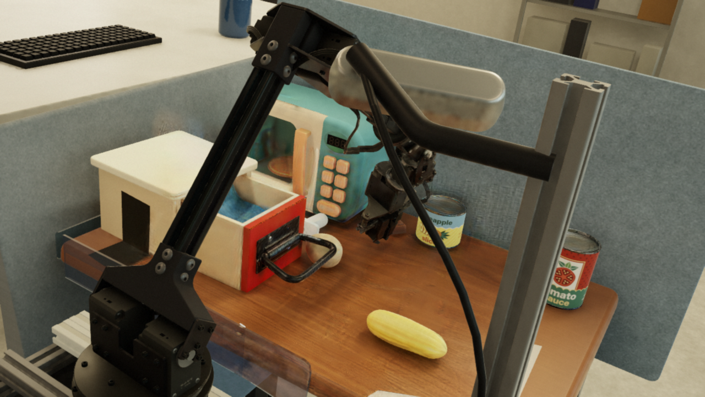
The spot at pixel [279, 47] lies at a distance from the computer keyboard located at [52, 49] of about 96 cm.
Comparing the computer keyboard located at [52, 49] and the drawer located at [255, 251], the smaller distance from the camera belongs to the drawer.
The Euclidean distance from the yellow vegetable located at [433, 347] to the drawer located at [255, 251] measures 22 cm.
